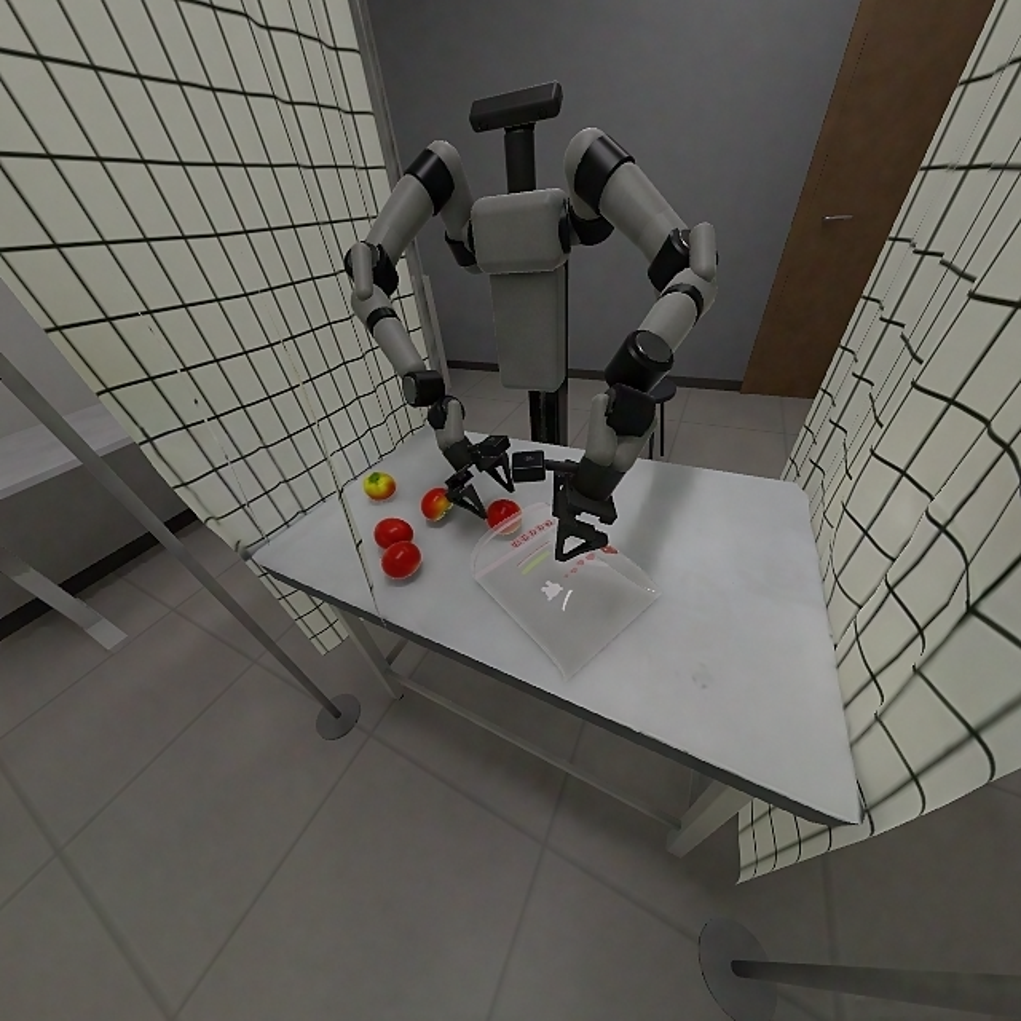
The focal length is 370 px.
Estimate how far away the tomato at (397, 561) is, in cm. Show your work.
True span ≈ 6.9 cm
Edge pixels: (383, 569), (419, 550)
Apparent span = √((419 - 383)² + (569 - 550)²) = 41 px
Distance from the camera = focal length × true span / apparent span = 370 × 6.9 / 41 = 62.3 cm
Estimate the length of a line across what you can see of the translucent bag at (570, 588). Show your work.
True span ≈ 25.7 cm
Edge pixels: (505, 518), (615, 638)
Apparent span = √((615 - 505)² + (638 - 518)²) = 163 px
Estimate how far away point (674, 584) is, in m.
0.609
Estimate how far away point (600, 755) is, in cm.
106.6
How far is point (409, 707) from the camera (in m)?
1.222
